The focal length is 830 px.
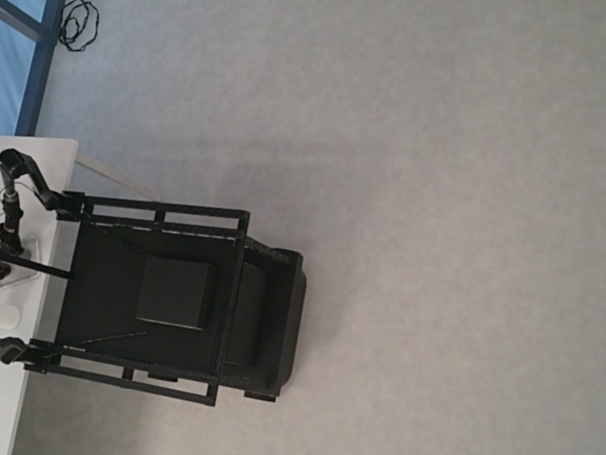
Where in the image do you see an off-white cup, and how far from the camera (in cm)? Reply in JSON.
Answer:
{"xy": [3, 317], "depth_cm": 315.0}

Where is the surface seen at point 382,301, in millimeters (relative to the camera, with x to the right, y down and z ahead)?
(335, 312, 3499)

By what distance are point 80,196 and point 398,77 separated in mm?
1488

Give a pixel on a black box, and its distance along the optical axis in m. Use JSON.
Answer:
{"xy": [160, 292], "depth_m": 2.967}

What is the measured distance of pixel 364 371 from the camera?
11.348 feet

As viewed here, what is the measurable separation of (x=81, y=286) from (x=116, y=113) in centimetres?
133.4

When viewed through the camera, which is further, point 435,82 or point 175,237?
point 435,82

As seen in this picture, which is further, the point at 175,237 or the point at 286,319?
the point at 286,319

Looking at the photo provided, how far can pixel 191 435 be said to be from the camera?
367.7 cm

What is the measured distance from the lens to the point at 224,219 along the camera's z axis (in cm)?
386.2

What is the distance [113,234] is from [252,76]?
1.209 metres

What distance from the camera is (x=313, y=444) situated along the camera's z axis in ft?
11.378

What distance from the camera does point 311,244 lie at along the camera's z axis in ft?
12.055

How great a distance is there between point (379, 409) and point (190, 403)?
88.0 cm

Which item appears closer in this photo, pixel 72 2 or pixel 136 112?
pixel 136 112

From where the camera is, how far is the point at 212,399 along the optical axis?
9.429ft

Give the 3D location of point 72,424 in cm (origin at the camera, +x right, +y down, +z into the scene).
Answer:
(-110.7, 94.6, 391.2)

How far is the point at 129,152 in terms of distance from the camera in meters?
4.147

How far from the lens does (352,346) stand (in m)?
3.502
